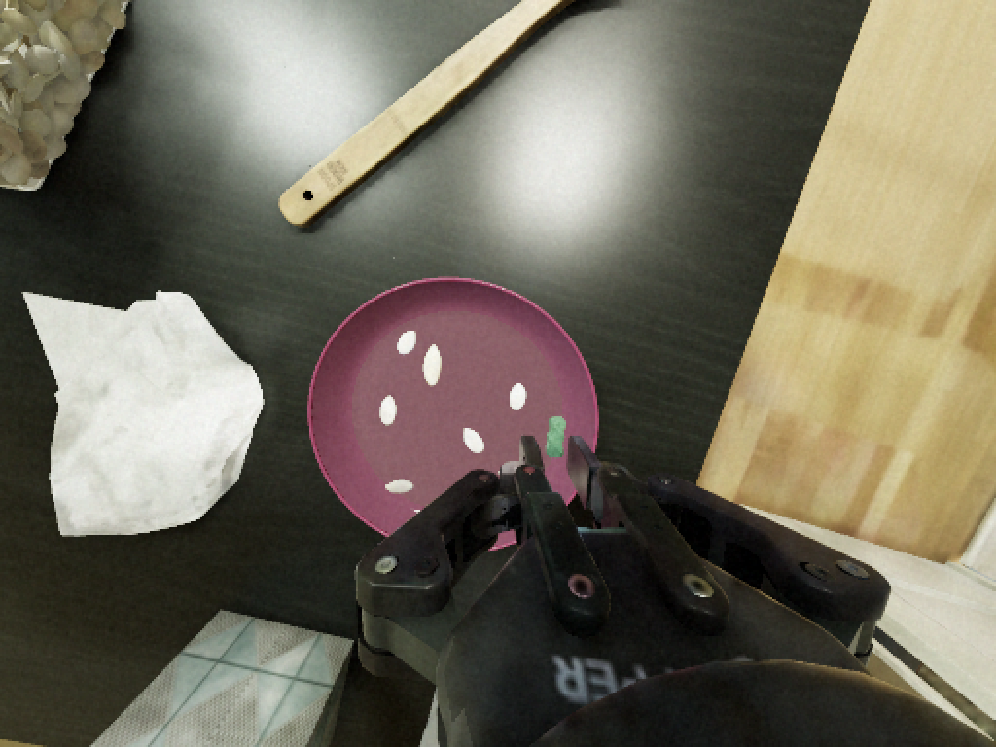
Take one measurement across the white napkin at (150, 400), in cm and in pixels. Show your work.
True size ≈ 16.0 cm
Opposite edges: (136, 301), (169, 526)
Size in the image = sqrt((169 - 136)^2 + (526 - 301)^2) = 227 px
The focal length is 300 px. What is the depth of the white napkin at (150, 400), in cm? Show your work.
Depth = focal length * true size / size in the image = 300 * 16.0 / 227 = 21.1 cm
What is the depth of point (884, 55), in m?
0.766
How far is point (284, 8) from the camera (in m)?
0.170
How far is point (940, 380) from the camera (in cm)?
91.3
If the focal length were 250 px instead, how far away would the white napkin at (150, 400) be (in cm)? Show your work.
Depth = focal length * true size / size in the image = 250 * 16.0 / 227 = 17.6 cm
